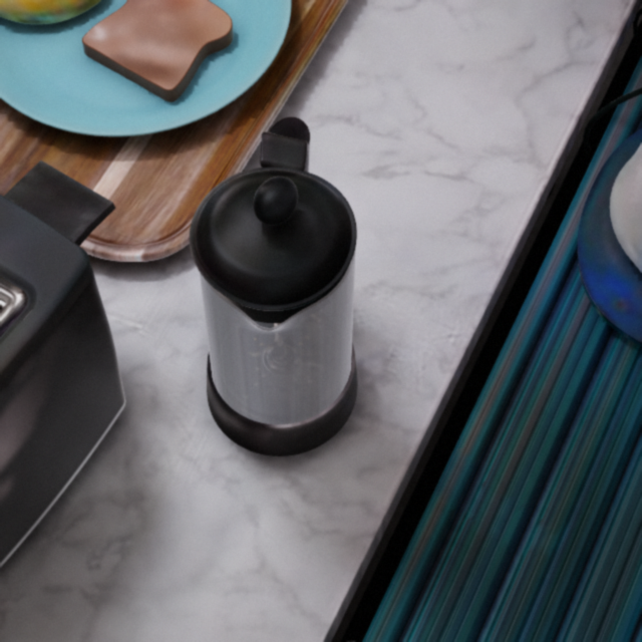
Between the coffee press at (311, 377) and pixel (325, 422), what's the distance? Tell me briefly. Close to 2.6 inches.
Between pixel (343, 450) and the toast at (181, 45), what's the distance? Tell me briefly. Close to 13.7 inches.
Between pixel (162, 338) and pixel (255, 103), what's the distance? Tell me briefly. Close to 8.1 inches.
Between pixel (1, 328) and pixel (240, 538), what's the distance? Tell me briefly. Close to 9.1 inches.
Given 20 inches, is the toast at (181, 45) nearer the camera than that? No
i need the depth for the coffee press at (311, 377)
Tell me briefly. Somewhere near 39.2 inches.
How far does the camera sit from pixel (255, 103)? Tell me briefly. The camera is 47.4 inches from pixel (255, 103).
